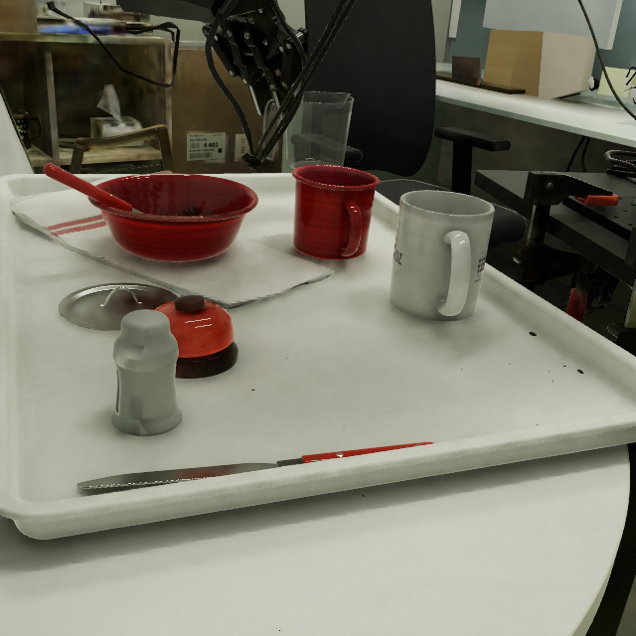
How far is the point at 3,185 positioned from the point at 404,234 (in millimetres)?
479

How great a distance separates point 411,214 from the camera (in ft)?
2.091

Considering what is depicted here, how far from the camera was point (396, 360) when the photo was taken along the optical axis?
0.584 m

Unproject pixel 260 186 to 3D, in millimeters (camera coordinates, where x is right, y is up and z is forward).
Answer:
(-75, 172, 993)

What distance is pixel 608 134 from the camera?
5.730 feet

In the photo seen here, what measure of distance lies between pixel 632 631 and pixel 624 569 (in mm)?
604

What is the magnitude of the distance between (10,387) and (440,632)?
0.957 feet

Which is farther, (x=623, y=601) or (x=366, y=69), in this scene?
(x=366, y=69)

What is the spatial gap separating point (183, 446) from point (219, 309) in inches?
5.08

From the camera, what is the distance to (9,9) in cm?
195.0

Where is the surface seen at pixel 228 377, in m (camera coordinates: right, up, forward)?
(-0.064, -0.042, 0.539)

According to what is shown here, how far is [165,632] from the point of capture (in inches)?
13.13

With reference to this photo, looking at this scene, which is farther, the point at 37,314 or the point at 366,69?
the point at 366,69

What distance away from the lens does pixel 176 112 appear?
103.62 inches

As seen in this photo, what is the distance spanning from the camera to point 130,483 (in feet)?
1.349

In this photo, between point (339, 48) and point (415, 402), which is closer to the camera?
point (415, 402)

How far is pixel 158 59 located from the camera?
7.456 ft
